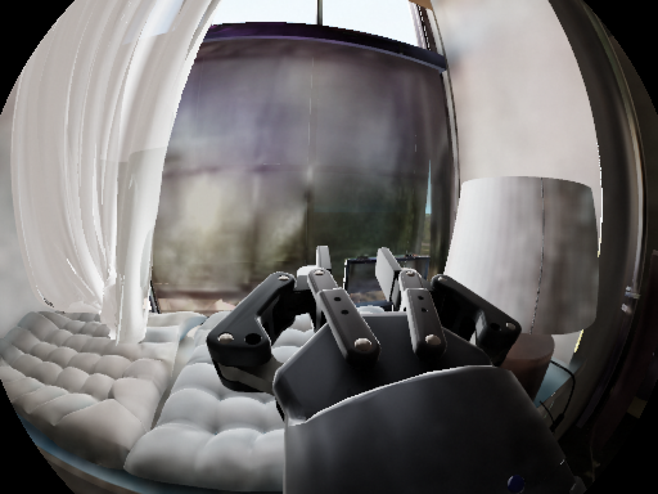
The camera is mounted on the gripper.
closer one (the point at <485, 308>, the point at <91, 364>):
point at <485, 308>
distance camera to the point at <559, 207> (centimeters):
17.4
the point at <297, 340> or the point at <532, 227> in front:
point at <532, 227>
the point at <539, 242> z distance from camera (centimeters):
18.6
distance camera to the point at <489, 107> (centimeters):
50.5
